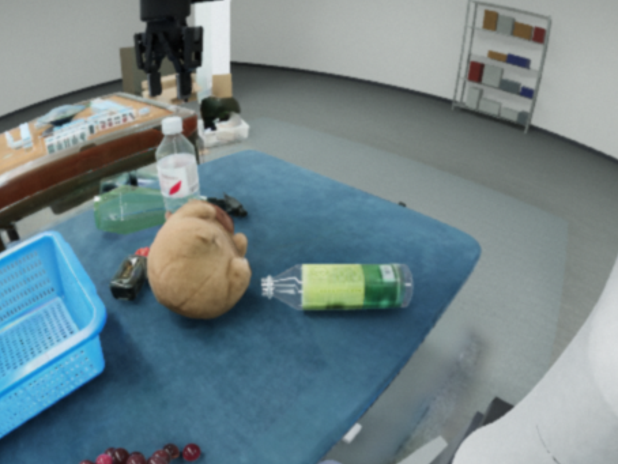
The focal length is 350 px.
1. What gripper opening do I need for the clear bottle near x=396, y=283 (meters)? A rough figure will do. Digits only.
0.06
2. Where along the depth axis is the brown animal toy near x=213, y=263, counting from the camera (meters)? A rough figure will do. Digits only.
0.40
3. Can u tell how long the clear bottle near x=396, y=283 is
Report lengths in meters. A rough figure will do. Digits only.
0.21
